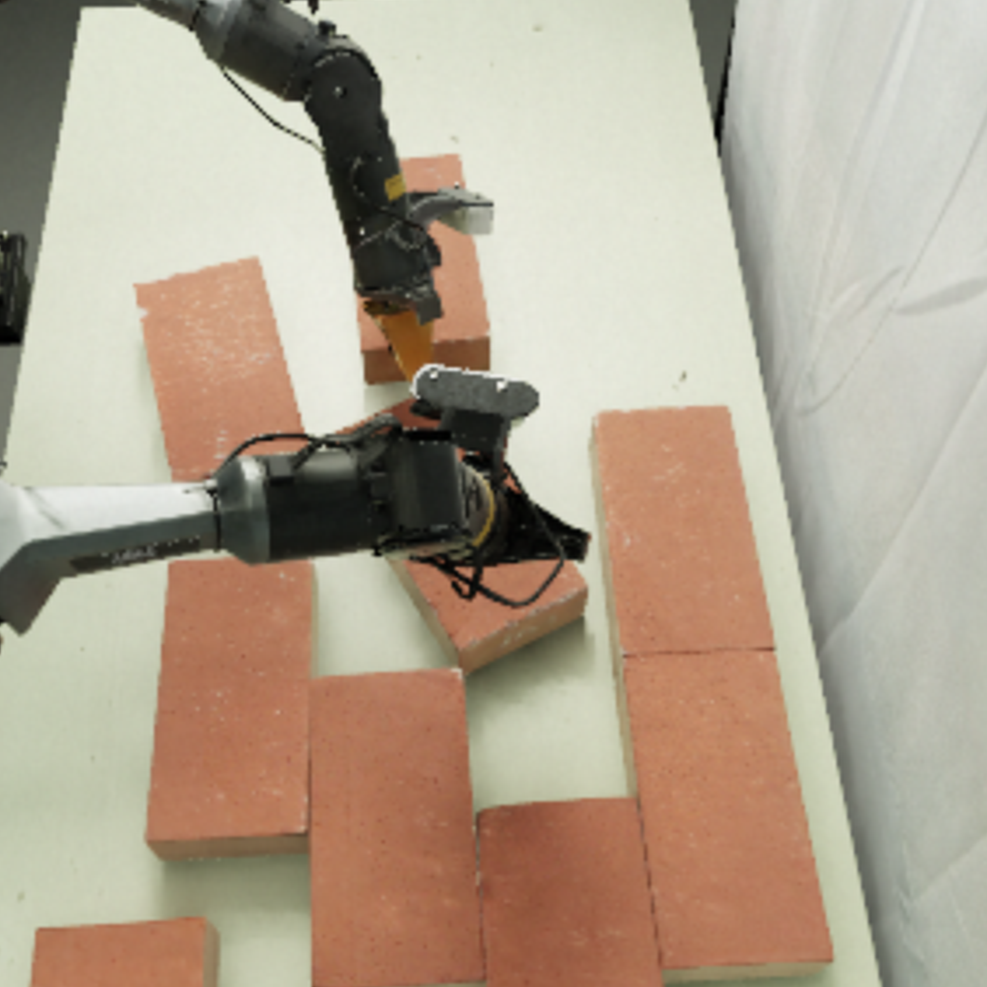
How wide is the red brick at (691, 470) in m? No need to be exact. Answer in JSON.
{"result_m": 0.13}
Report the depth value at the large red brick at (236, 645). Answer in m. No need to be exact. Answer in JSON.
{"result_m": 0.90}
